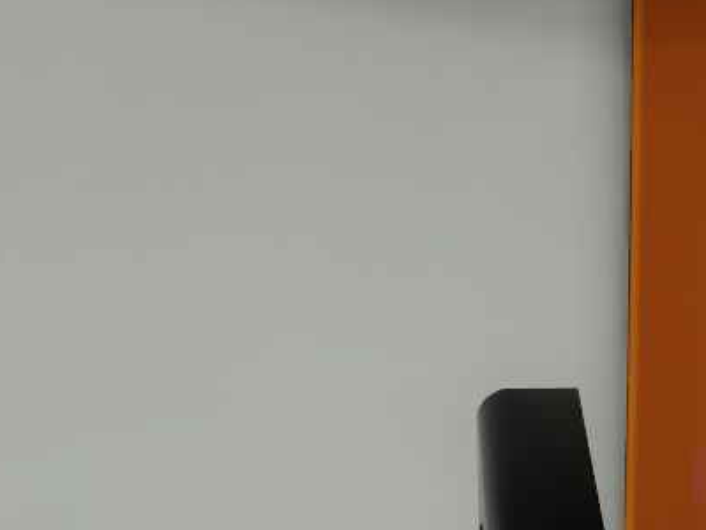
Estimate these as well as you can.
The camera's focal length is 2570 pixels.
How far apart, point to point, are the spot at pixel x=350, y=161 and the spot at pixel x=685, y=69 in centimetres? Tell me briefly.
The distance is about 2.9 centimetres.
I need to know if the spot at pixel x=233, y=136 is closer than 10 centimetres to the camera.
nope
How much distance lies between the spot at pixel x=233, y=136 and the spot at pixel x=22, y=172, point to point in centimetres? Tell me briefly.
1.8 centimetres or so.
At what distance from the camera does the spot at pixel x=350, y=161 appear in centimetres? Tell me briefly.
It's about 21.6 centimetres away.
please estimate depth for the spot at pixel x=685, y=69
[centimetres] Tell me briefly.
It's 21.0 centimetres away.
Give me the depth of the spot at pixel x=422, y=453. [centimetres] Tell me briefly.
Close to 22.5 centimetres.
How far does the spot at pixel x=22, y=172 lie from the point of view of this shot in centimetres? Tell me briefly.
Roughly 21.7 centimetres.
